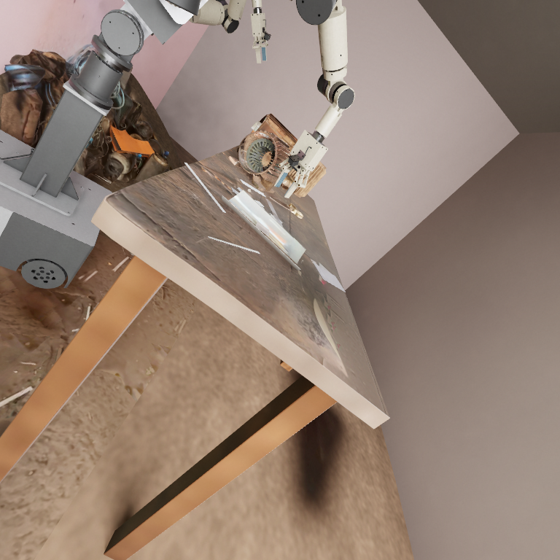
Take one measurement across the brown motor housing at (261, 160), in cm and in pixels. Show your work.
Real size ≈ 15.8 cm
Endpoints: (251, 174), (280, 138)
Apparent size = √((280 − 251)² + (174 − 138)²) = 46 px
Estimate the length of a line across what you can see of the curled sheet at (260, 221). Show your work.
Real size ≈ 23.1 cm
Endpoints: (234, 196), (300, 258)
Apparent size = √((300 − 234)² + (258 − 196)²) = 91 px
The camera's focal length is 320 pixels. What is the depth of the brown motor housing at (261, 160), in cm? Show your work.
Distance = focal length × real size / apparent size = 320 × 15.8 / 46 = 109.9 cm
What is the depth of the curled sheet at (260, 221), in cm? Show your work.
Distance = focal length × real size / apparent size = 320 × 23.1 / 91 = 81.2 cm
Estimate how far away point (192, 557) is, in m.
1.008
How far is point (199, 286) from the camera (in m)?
0.453
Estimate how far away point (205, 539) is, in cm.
106.8
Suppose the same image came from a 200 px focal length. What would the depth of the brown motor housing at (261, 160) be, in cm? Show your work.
Distance = focal length × real size / apparent size = 200 × 15.8 / 46 = 68.7 cm
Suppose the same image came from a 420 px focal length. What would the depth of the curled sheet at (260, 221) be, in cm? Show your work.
Distance = focal length × real size / apparent size = 420 × 23.1 / 91 = 106.6 cm
